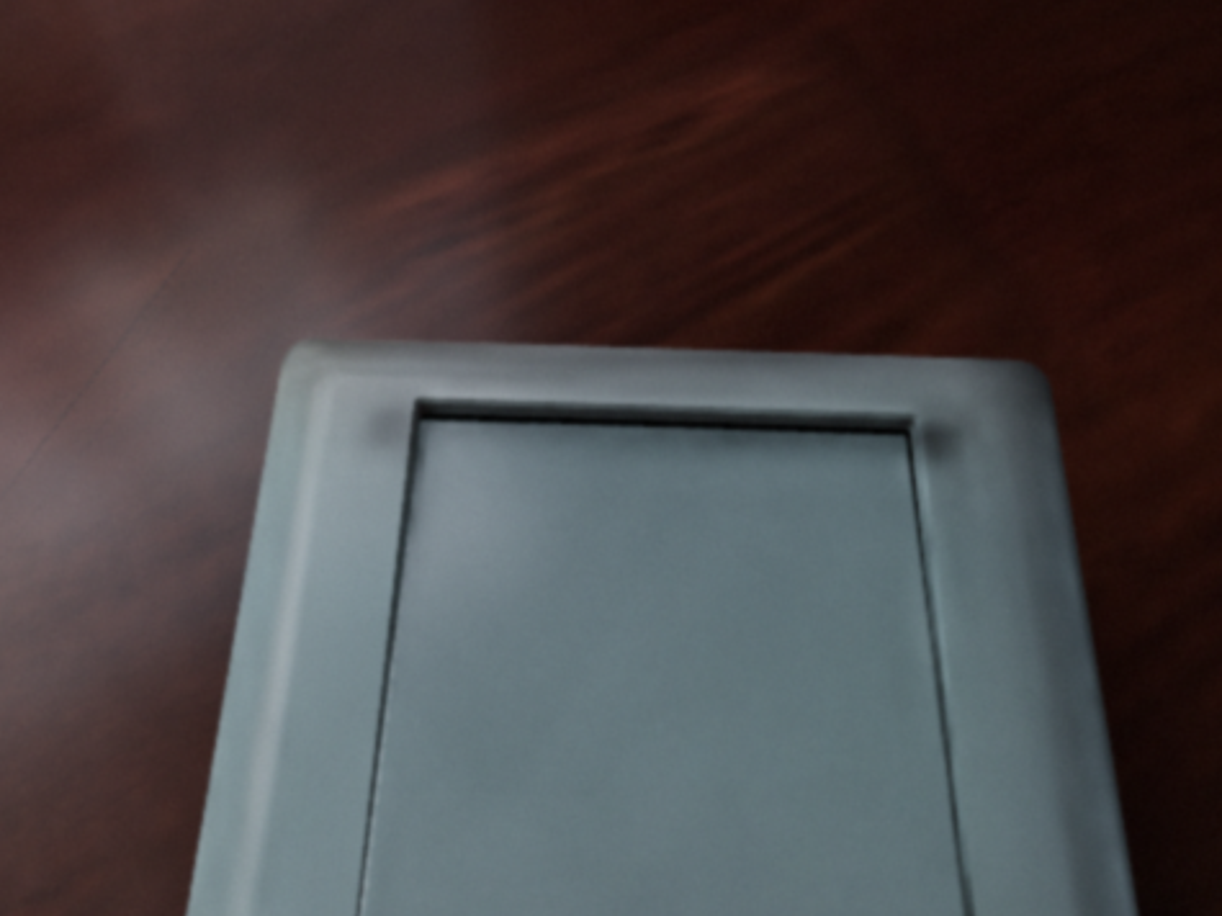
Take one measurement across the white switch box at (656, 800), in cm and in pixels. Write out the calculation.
Physical size: about 8.4 cm
Edges: (208, 782), (1121, 820)
Apparent size = sqrt((1121 - 208)^2 + (820 - 782)^2) = 914 px
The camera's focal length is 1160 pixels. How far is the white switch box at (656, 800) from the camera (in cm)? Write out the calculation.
Depth = focal length * physical size / apparent size = 1160 * 8.4 / 914 = 10.7 cm
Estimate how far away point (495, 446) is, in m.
0.124
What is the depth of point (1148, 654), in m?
0.175
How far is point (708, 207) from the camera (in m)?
0.210
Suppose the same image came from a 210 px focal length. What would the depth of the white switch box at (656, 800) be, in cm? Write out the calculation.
Depth = focal length * physical size / apparent size = 210 * 8.4 / 914 = 1.9 cm
